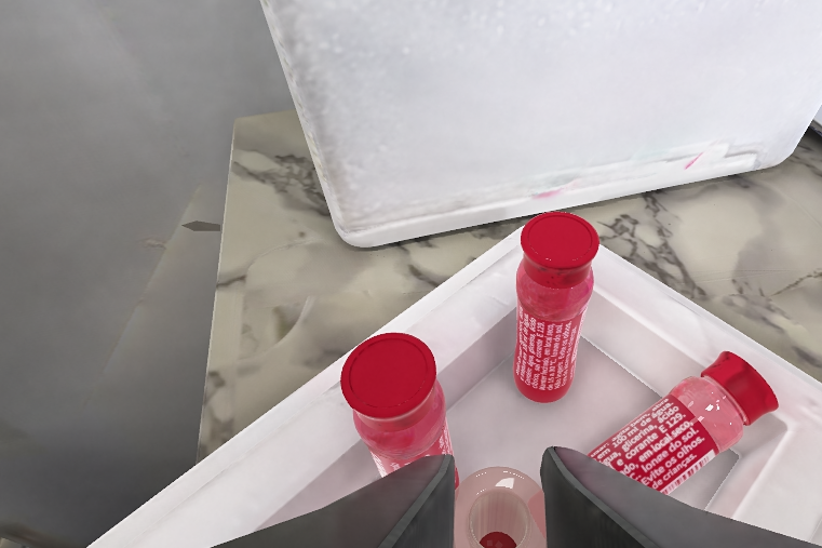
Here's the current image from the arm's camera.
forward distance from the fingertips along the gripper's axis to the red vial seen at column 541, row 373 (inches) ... 3
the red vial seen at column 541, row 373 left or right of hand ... right
